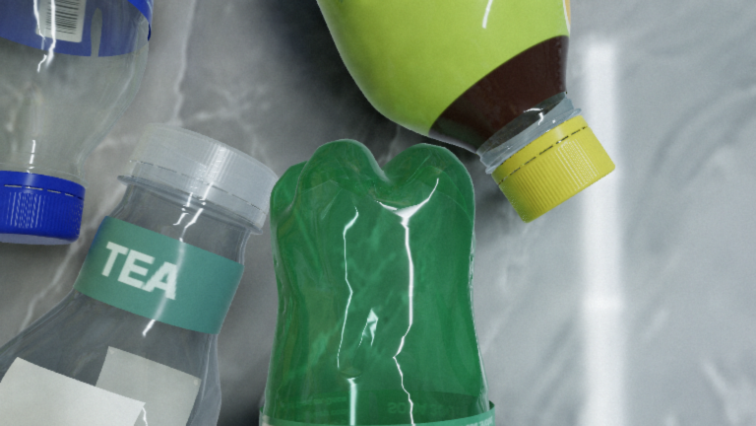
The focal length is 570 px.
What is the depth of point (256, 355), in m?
0.183
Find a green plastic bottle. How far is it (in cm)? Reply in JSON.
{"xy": [365, 284], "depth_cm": 13.3}
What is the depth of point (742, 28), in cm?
21.1
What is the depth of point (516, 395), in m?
0.184
